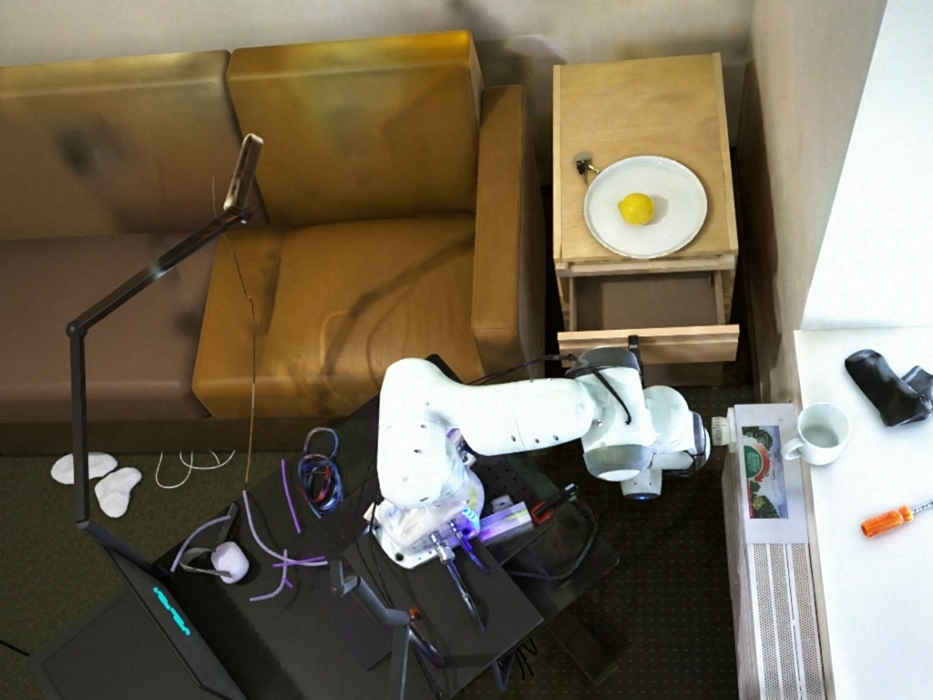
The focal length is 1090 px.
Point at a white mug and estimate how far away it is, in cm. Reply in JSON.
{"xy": [825, 427], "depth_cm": 204.0}
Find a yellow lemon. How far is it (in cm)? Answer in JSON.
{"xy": [639, 213], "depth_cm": 231.9}
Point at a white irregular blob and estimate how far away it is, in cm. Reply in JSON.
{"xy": [120, 488], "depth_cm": 309.9}
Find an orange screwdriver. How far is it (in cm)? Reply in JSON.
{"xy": [882, 524], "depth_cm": 192.8}
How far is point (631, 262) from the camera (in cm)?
237.3
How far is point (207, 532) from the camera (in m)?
2.190
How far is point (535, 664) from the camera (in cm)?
268.5
